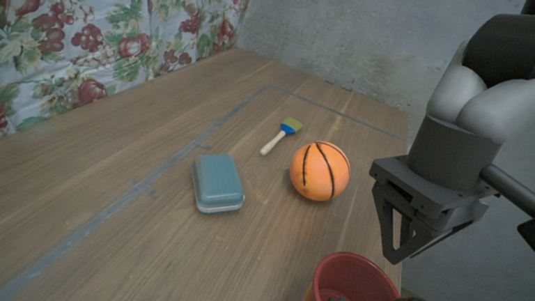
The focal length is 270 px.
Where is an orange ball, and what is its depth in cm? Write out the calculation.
Position in the image: (329, 171)
Opposite edges: (289, 171), (350, 171)
Apparent size = 350 - 289 = 61 px
Actual size ≈ 11.3 cm
Distance from the camera = focal length × actual size / apparent size = 270 × 11.3 / 61 = 50.0 cm
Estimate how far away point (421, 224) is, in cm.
21.6
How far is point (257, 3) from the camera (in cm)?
106.3
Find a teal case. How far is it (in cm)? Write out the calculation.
Position in the image: (215, 176)
Opposite edges: (194, 187), (239, 180)
Apparent size = √((239 - 194)² + (187 - 180)²) = 46 px
Actual size ≈ 7.9 cm
Distance from the camera = focal length × actual size / apparent size = 270 × 7.9 / 46 = 46.4 cm
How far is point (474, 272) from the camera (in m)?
1.215
